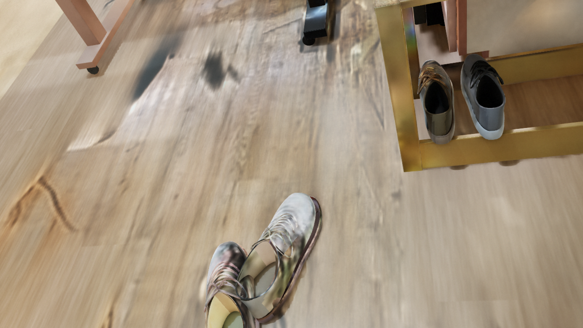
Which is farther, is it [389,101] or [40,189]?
[40,189]

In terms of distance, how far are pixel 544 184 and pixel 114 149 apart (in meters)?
1.234

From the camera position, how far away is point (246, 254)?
1117 mm

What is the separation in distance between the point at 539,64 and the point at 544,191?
0.358 m

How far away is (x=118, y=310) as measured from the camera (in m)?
1.115

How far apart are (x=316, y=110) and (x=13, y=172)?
1.053 m

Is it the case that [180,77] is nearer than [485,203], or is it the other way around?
[485,203]

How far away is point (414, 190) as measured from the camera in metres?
1.104

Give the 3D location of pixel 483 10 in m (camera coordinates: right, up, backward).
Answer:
(0.455, 0.363, -1.110)

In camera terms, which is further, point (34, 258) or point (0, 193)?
point (0, 193)

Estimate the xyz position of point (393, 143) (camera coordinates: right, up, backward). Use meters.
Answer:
(0.264, 0.052, -1.215)

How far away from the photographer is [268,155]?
1312 mm

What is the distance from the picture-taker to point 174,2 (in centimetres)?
209.9

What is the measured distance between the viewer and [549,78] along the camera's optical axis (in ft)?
3.956

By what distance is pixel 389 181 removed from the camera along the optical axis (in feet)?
3.747

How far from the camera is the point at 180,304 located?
1.079 meters

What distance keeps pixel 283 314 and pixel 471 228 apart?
43.8 centimetres
